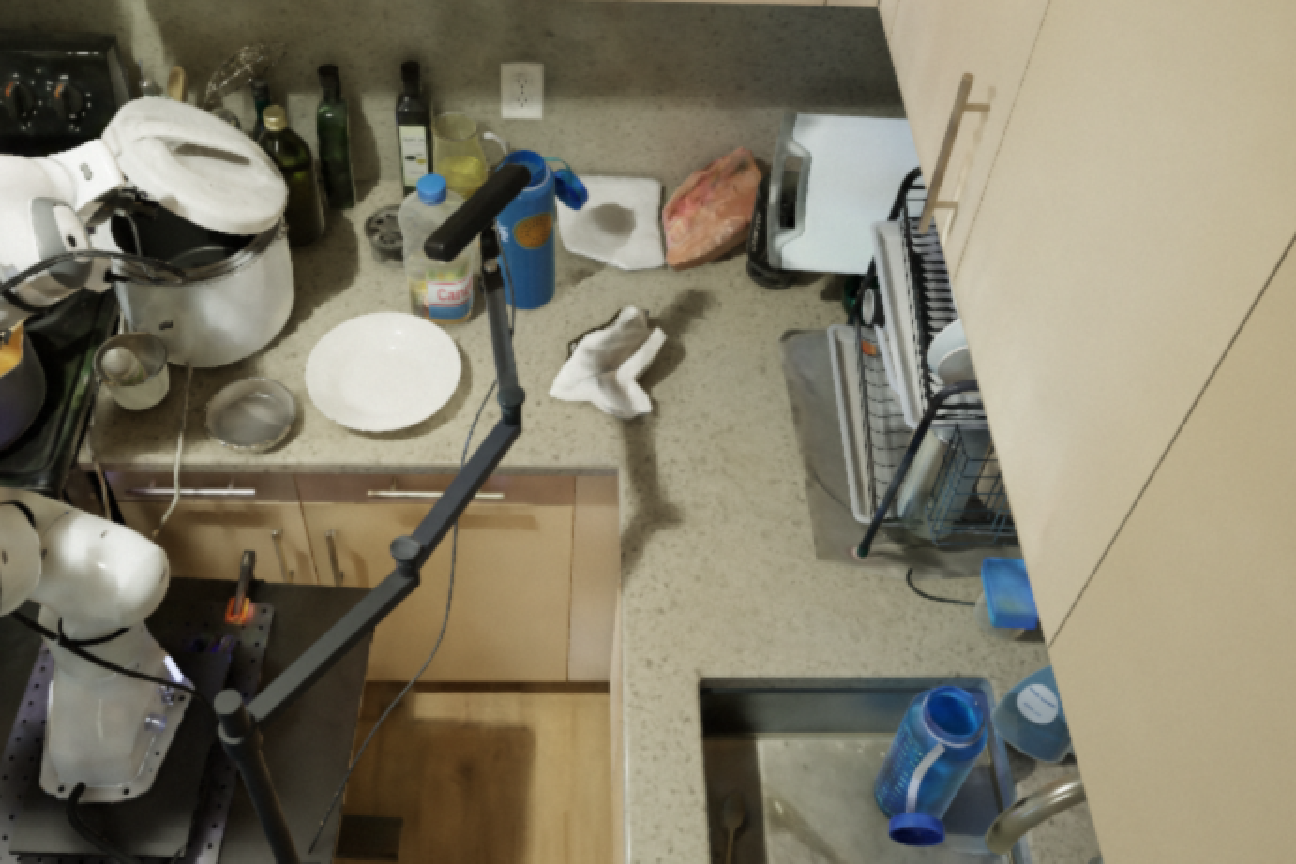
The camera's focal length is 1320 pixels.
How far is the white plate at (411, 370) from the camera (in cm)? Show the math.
Actual size ≈ 23.1 cm
Opposite edges: (306, 372), (460, 372)
Apparent size = 460 - 306 = 154 px
Distance from the camera = focal length · actual size / apparent size = 1320 · 23.1 / 154 = 198.0 cm
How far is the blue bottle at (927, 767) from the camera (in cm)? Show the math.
Actual size ≈ 20.5 cm
Opposite edges: (895, 841), (961, 689)
Apparent size = √((961 - 895)² + (841 - 689)²) = 166 px
Distance from the camera = focal length · actual size / apparent size = 1320 · 20.5 / 166 = 163.0 cm
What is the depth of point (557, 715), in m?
2.58
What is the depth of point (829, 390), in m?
2.06
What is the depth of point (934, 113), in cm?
147.1
